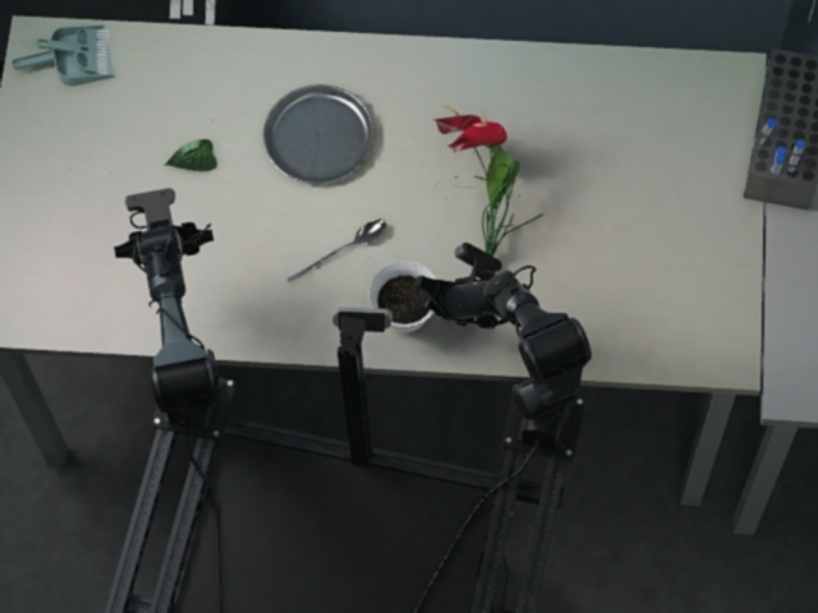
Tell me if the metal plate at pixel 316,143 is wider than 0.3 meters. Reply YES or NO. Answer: NO
